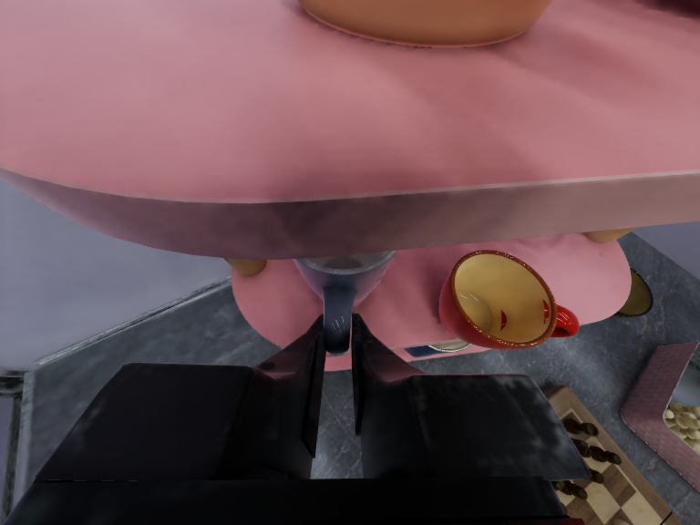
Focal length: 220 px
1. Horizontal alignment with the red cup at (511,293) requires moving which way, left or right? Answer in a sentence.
To reach the red cup at (511,293), the hand has to go right.
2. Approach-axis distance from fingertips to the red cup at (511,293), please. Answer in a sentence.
The remaining forward travel before the fingers are even with the red cup at (511,293) is 24 millimeters.
